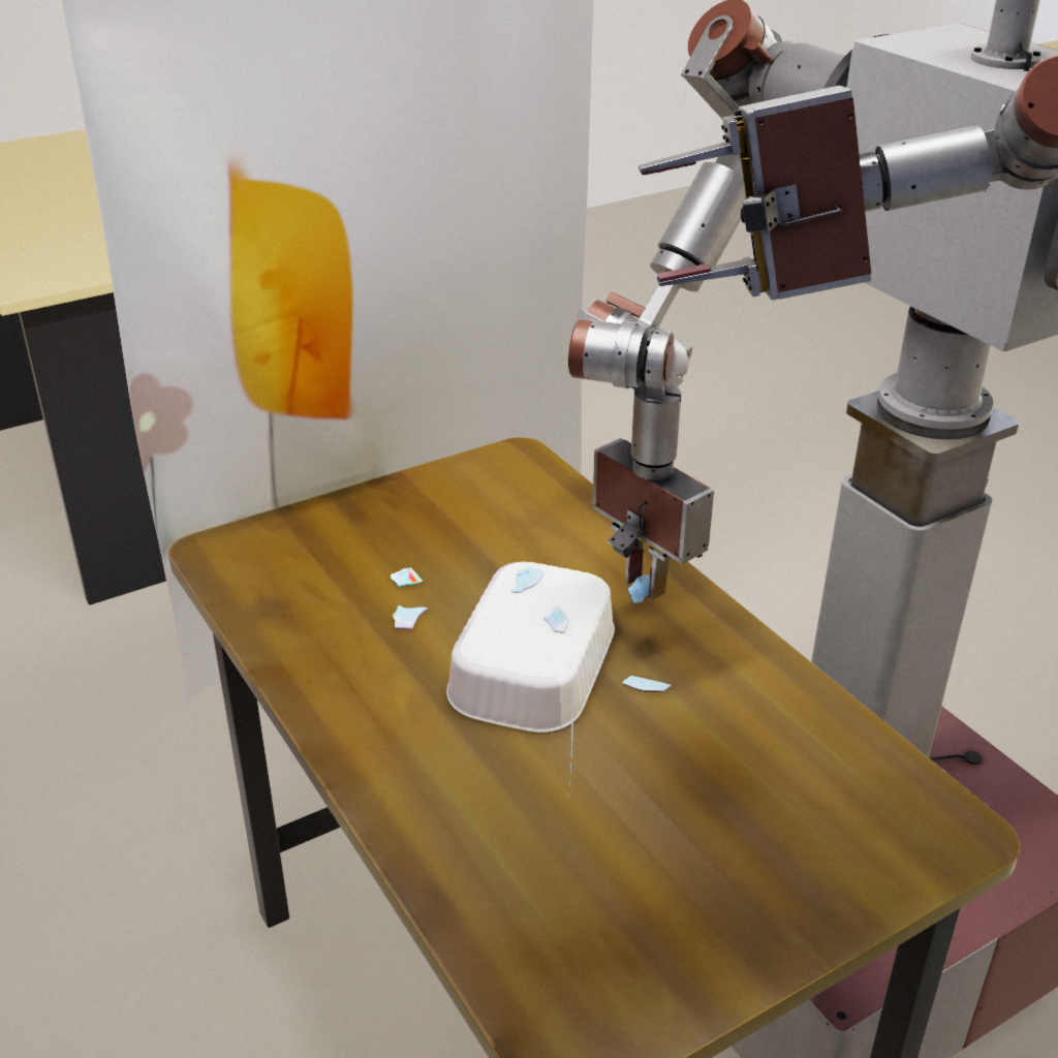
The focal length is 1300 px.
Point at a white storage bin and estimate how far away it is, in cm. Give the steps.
Position in the image: (528, 683)
Edges: (468, 620), (598, 672)
Apparent size = √((598 − 468)² + (672 − 620)²) = 140 px
Real size ≈ 16.8 cm
Depth = focal length × real size / apparent size = 1300 × 16.8 / 140 = 156.0 cm
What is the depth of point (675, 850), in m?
1.34
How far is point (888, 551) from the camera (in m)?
1.64
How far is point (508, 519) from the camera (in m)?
1.85
